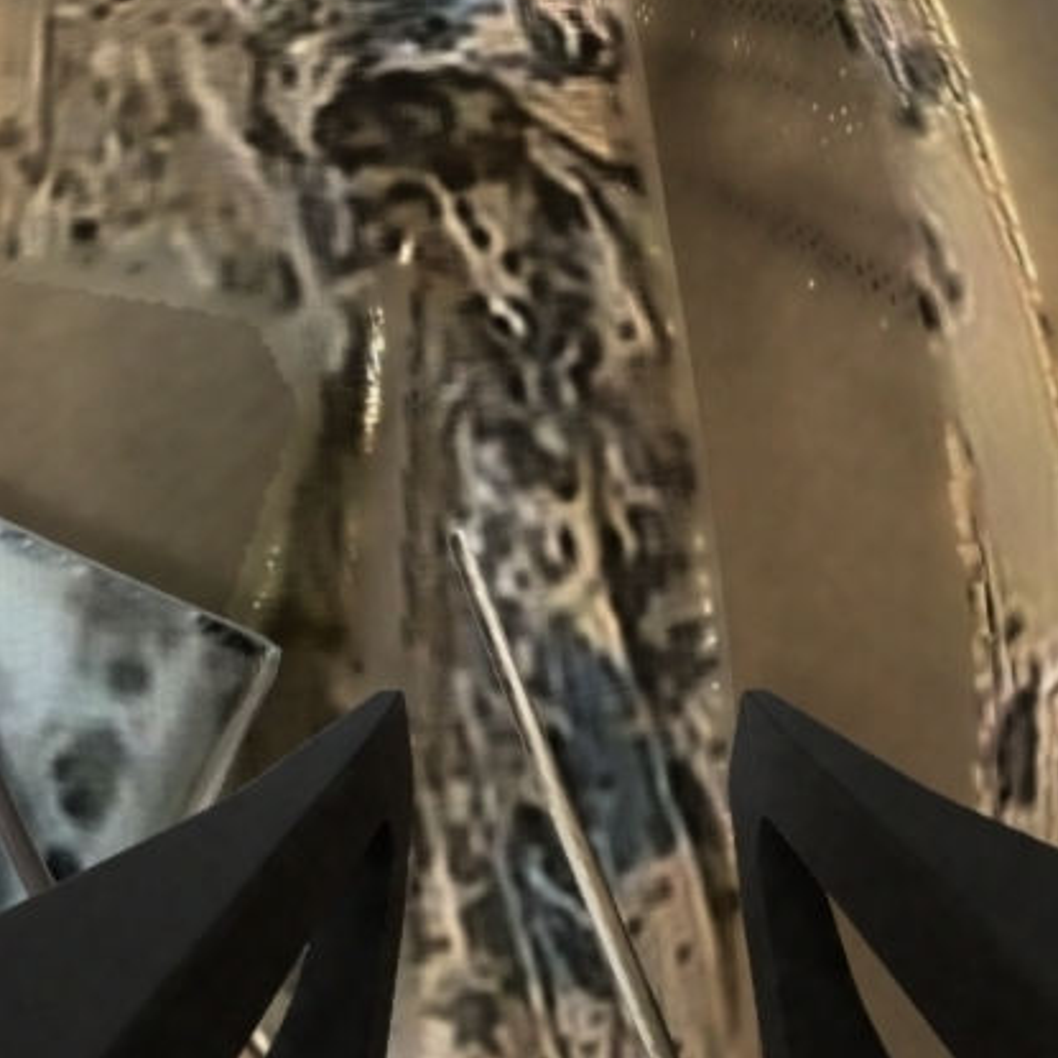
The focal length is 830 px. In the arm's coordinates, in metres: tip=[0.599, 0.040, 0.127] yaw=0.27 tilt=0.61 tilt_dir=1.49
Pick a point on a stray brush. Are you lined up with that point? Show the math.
Stray brush: at (557, 783)
Going straight down, the gripper lands at: (490, 700)
Offset right in the image ≈ 0.012 m
Offset up in the image ≈ -0.015 m
Image right, in the arm's axes = (cos(yaw), sin(yaw)) = (cos(0.27), sin(0.27)) = (0.964, 0.267)
Image up, in the arm's axes = (-sin(yaw), cos(yaw)) = (-0.267, 0.964)
Move = offset right × image right + offset up × image up = 0.012 × (0.964, 0.267) + (-0.015) × (-0.267, 0.964) = (0.016, -0.011) m
New position = tip + move = (0.599, 0.040) + (0.016, -0.011) = (0.615, 0.029) m
Length of the move = √(0.016² + (-0.011)²) = 0.019 m
Lined up (within 0.02 m)? 0.019 < 0.02, so yes
